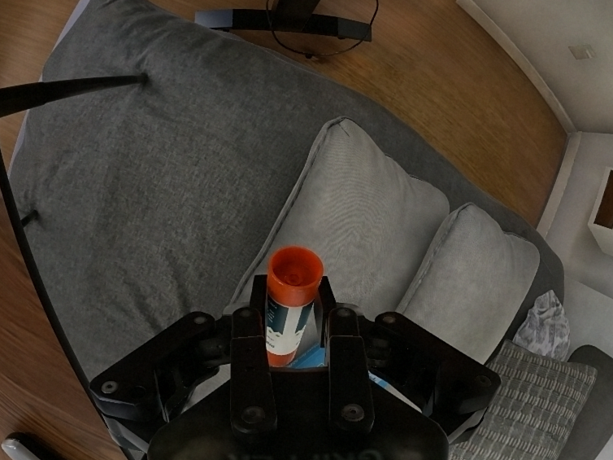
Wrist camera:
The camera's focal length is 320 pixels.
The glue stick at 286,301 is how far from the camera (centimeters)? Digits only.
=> 15.2
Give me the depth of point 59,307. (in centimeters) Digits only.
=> 62.6
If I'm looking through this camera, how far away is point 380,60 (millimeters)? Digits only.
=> 1147
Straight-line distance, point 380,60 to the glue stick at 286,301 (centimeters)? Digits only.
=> 127.0
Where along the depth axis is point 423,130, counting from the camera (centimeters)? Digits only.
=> 126.1
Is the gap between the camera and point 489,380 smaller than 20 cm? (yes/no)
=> yes
